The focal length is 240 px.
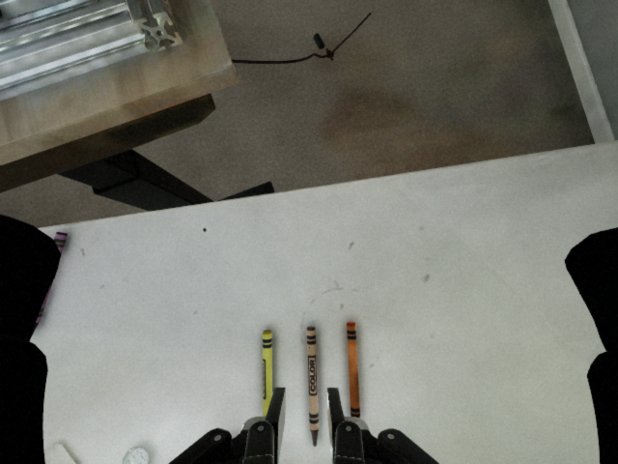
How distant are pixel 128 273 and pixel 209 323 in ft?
0.29

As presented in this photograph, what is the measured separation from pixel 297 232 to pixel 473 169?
17.7 centimetres

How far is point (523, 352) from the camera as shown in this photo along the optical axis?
0.669 feet

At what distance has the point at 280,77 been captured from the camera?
1190mm

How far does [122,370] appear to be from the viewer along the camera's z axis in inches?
8.04

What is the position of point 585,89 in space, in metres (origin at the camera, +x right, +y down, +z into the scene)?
(1.332, -0.686, 1.139)

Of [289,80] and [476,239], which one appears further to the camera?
[289,80]

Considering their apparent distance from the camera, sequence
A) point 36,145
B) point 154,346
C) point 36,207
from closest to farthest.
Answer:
1. point 154,346
2. point 36,145
3. point 36,207

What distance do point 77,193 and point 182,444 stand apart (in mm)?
1401

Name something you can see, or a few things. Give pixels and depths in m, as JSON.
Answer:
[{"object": "brown crayon", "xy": [312, 408], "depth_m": 0.192}, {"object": "yellow crayon", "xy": [266, 343], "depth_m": 0.198}, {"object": "orange crayon", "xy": [352, 382], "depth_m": 0.194}]

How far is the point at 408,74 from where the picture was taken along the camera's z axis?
46.72 inches

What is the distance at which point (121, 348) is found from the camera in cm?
20.7

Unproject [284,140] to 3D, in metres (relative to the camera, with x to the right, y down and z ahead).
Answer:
(-0.119, -0.443, 1.147)

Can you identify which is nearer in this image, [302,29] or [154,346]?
[154,346]

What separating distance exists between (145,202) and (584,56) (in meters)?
1.96

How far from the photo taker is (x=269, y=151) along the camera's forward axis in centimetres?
114.1

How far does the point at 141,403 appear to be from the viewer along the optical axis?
20.1 cm

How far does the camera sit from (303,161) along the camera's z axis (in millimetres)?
1133
